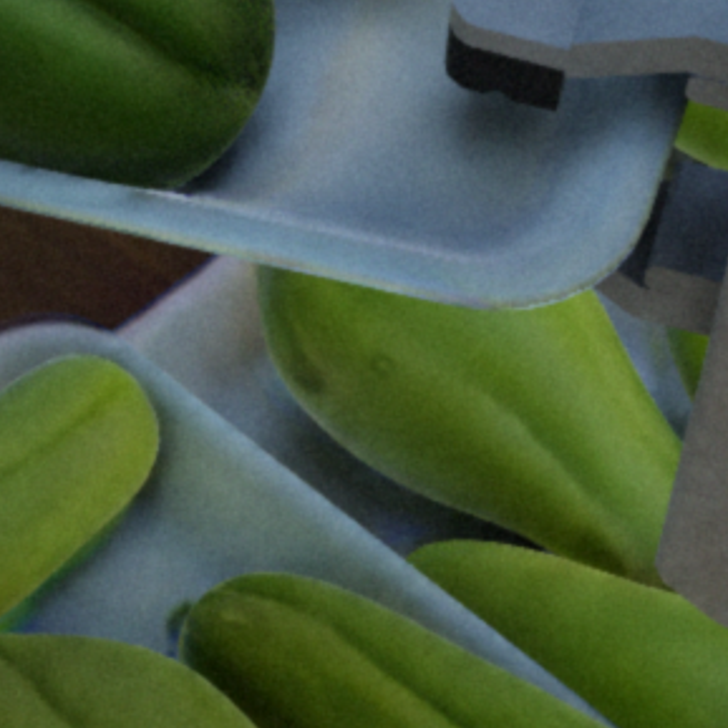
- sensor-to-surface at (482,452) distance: 30.0in
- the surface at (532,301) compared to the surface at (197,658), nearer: the surface at (532,301)
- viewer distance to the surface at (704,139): 32.0in
